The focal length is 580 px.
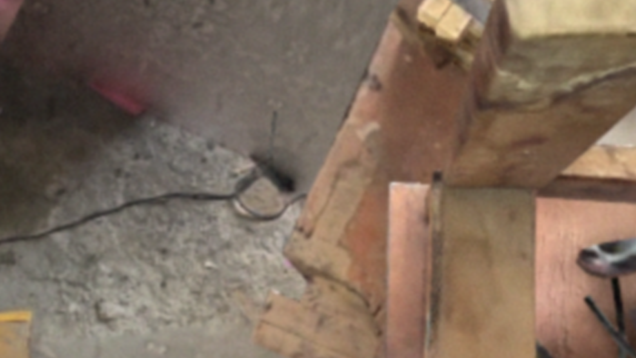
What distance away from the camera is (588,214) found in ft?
1.16

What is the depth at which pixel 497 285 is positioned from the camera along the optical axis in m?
0.25

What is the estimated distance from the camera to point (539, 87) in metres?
0.15

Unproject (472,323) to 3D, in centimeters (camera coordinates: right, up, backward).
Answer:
(7.0, -6.5, -25.1)

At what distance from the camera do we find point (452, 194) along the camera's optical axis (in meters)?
0.27

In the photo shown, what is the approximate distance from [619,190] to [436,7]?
17.0cm

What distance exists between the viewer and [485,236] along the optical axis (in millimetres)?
258

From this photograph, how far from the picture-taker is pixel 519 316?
247 mm

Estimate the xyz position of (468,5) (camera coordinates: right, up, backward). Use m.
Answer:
(0.095, 0.108, -0.365)

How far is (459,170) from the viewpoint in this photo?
9.22 inches

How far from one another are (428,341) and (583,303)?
14.8 centimetres

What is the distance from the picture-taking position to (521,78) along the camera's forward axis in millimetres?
148

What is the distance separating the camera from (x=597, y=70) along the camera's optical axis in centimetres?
14.1

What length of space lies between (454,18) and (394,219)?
0.427 ft

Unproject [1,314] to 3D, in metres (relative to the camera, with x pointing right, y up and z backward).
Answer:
(-0.648, -0.286, -1.282)
